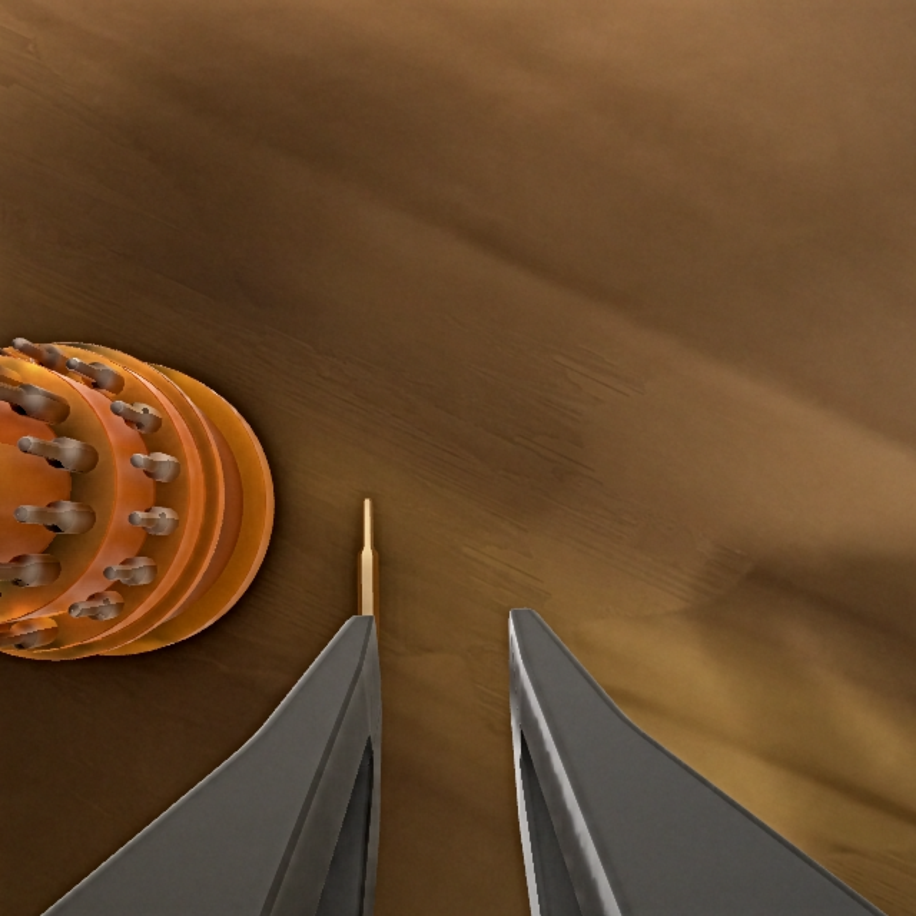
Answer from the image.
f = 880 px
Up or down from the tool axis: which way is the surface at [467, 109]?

Up

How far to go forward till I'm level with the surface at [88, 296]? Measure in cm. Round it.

Roughly 9cm

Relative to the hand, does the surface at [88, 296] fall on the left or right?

Left

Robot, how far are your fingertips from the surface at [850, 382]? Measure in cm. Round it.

Roughly 11cm

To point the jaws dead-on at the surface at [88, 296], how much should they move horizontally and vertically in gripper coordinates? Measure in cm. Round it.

Left 7cm; up 2cm

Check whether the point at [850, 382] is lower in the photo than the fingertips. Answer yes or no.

No

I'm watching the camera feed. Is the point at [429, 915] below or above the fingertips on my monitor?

Below

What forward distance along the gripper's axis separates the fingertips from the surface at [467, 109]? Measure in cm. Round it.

Roughly 11cm

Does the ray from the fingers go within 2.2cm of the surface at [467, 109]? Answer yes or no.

No

